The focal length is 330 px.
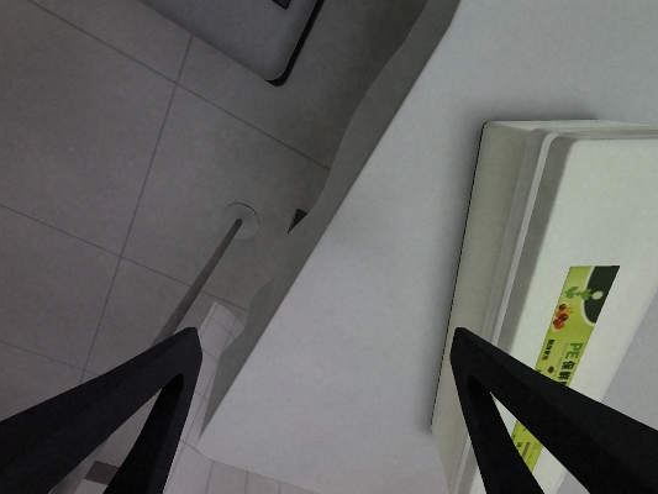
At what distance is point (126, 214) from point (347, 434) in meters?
0.996

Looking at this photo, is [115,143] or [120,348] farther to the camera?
[120,348]

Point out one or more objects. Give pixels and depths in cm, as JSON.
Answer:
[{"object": "cream box lid", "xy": [593, 278], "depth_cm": 19.0}]

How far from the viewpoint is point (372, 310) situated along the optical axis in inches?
12.32

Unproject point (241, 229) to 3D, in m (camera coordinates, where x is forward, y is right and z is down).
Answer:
(1.071, -0.279, -0.057)

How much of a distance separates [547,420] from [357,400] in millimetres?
331

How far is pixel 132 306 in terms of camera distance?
1.226 meters

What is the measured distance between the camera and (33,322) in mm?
1262

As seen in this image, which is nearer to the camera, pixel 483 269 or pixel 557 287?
pixel 557 287

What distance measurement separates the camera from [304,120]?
935mm

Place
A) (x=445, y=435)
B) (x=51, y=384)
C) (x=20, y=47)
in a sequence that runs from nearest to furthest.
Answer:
(x=445, y=435) < (x=20, y=47) < (x=51, y=384)

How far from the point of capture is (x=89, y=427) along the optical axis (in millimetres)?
65

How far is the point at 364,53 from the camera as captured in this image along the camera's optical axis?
86.1 centimetres

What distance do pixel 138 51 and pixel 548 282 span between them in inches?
41.33

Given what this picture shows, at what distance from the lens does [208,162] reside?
38.96 inches

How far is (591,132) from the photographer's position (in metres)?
0.166

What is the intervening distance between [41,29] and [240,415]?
1.067 meters

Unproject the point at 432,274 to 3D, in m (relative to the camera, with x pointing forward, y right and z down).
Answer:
(0.295, 0.092, 0.025)
